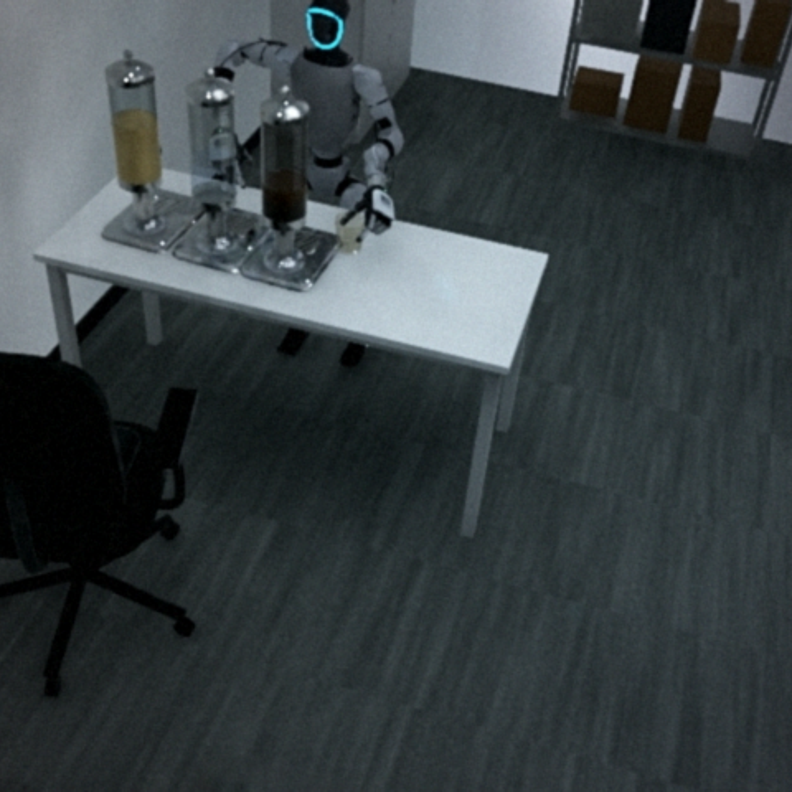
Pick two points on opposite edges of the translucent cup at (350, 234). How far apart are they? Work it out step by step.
Real size ≈ 13.2 cm
Endpoints: (350, 211), (350, 255)
Apparent size = 255 - 211 = 44 px
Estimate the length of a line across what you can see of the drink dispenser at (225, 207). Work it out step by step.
Real size ≈ 42.0 cm
Endpoints: (219, 270), (234, 125)
Apparent size = √((234 - 219)² + (270 - 125)²) = 146 px
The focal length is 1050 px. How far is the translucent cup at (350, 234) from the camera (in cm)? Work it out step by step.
Depth = focal length · real size / apparent size = 1050 · 13.2 / 44 = 315.0 cm
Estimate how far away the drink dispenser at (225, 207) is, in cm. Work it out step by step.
Depth = focal length · real size / apparent size = 1050 · 42.0 / 146 = 302.1 cm
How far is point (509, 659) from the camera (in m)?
2.95
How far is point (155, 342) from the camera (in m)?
3.84
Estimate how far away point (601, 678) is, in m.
2.92
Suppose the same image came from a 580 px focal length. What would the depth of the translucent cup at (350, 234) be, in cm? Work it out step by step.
Depth = focal length · real size / apparent size = 580 · 13.2 / 44 = 174.0 cm
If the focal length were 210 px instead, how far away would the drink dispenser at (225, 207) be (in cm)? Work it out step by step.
Depth = focal length · real size / apparent size = 210 · 42.0 / 146 = 60.4 cm
